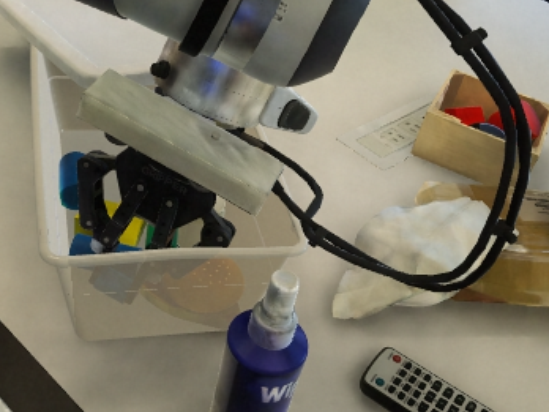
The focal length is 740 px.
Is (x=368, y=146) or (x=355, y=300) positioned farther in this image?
(x=368, y=146)

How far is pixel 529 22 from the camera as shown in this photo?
1.280 metres

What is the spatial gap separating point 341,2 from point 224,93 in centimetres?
13.1

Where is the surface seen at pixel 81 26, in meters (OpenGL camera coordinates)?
(-0.202, 0.188, -0.757)

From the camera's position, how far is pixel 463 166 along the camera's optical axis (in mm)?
879

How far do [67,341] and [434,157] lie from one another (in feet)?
1.614

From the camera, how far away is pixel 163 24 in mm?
406

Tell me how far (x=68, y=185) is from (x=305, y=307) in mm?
245

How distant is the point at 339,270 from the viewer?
72.1 cm

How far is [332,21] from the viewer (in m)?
0.395

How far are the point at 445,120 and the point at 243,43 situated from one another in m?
0.503

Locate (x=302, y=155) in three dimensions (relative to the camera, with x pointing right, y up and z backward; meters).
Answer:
(0.032, 0.058, -0.855)

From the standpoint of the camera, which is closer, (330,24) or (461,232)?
(330,24)

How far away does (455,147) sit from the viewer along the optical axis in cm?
87.1

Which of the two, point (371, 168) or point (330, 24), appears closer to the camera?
point (330, 24)

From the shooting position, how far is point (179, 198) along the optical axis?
1.845ft

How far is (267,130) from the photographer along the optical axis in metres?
0.881
